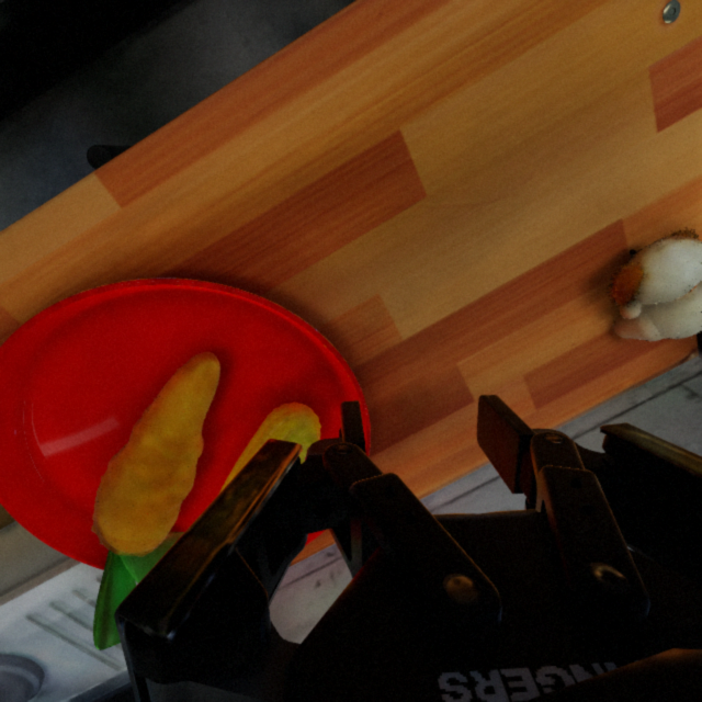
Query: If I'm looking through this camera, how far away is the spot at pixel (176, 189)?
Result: 171 millimeters
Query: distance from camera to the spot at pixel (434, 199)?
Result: 190 millimeters
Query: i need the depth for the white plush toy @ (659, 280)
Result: 189 millimeters
